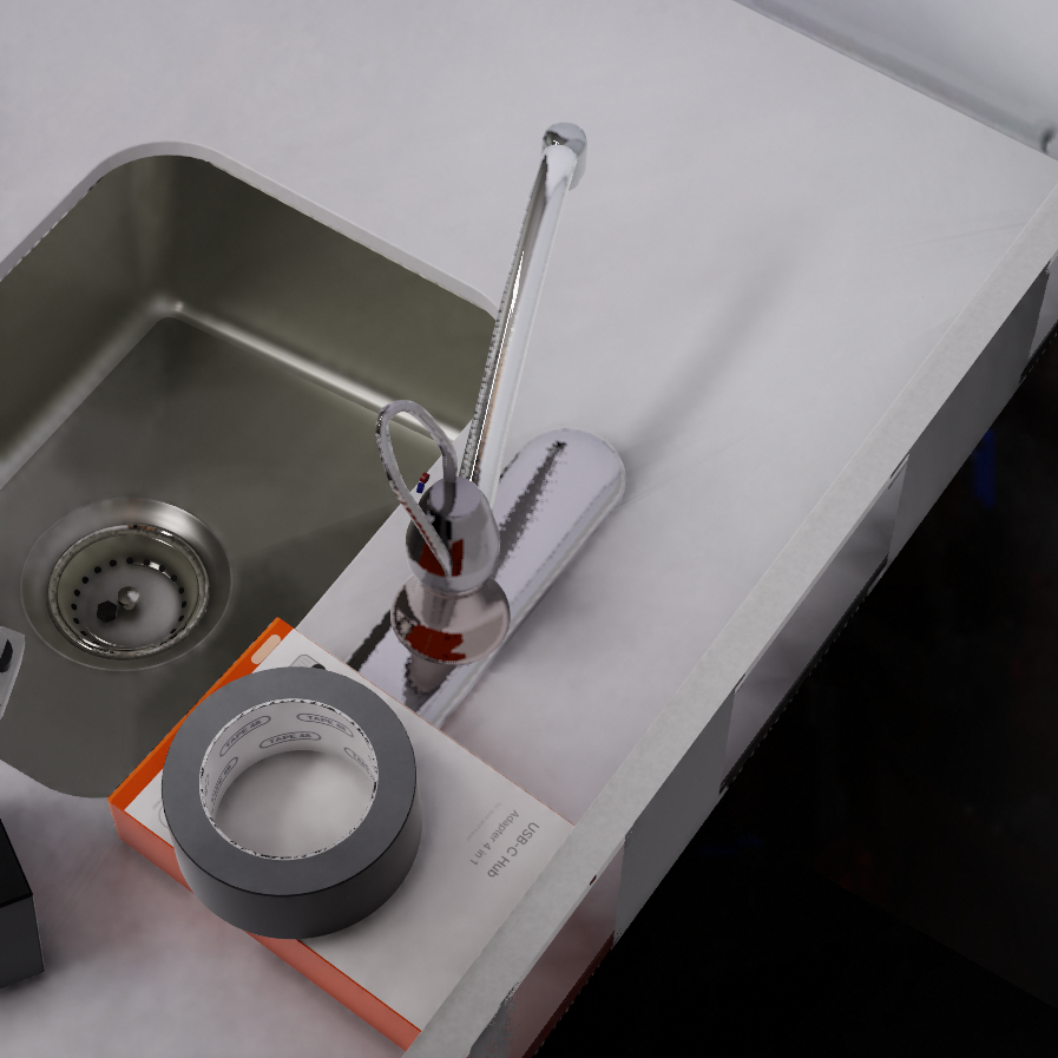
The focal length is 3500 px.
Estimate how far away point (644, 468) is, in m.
1.821
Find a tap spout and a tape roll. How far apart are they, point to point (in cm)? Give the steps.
Tap spout: pixel (525, 280), depth ≈ 173.6 cm
Tape roll: pixel (243, 713), depth ≈ 160.3 cm
Difference across the image ≈ 24.1 cm
Depth difference = 173.6 − 160.3 = 13.3 cm
Total distance = √(difference across the image² + depth difference²) = √(24.1² + 13.3²) = 27.5 cm
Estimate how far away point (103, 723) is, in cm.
189.0
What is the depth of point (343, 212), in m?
1.914
